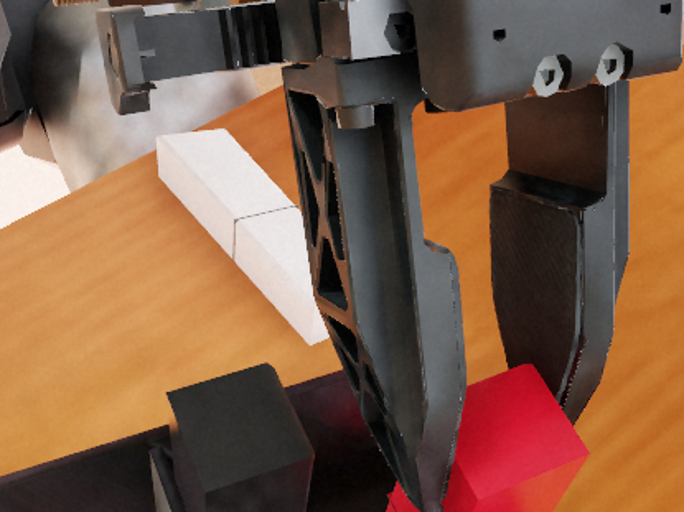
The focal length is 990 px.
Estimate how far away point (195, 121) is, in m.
0.421
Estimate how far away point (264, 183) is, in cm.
30.7
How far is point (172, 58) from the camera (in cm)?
14.6
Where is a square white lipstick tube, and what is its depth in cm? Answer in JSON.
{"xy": [272, 246], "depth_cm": 29.3}
